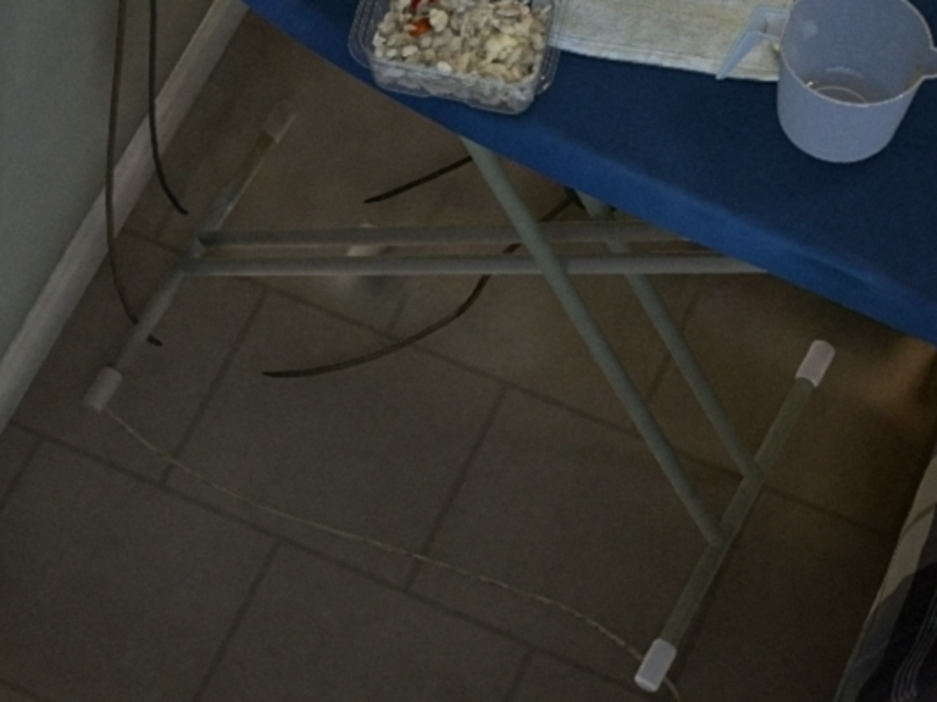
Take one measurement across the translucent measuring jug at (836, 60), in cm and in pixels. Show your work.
Real size ≈ 15.0 cm
Edge pixels: (767, 5), (903, 114)
Apparent size = √((903 - 767)² + (114 - 5)²) = 174 px
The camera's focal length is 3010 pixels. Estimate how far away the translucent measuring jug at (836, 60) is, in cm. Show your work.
Depth = focal length · real size / apparent size = 3010 · 15.0 / 174 = 259.5 cm
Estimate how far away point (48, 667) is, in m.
3.46
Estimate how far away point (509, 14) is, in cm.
274.6
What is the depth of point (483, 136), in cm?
276.1
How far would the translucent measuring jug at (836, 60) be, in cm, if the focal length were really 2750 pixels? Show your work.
Depth = focal length · real size / apparent size = 2750 · 15.0 / 174 = 237.1 cm
